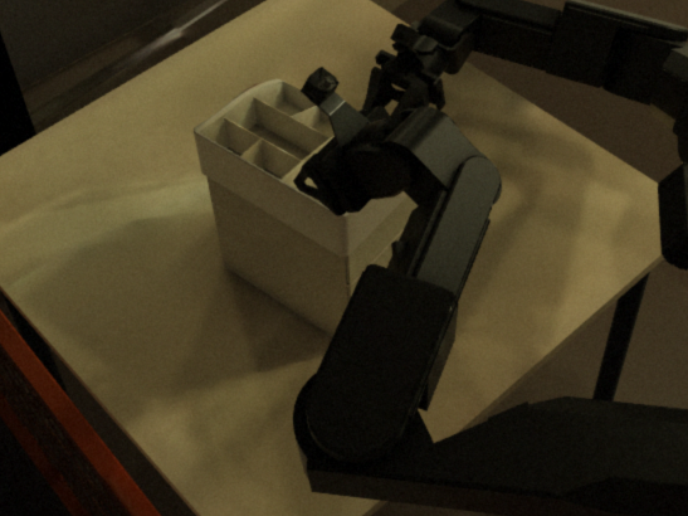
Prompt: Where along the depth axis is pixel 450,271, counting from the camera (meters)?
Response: Approx. 0.969 m.

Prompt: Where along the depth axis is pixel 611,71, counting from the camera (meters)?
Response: Approx. 1.470 m.

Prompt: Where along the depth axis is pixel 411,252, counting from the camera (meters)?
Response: Approx. 0.974 m.

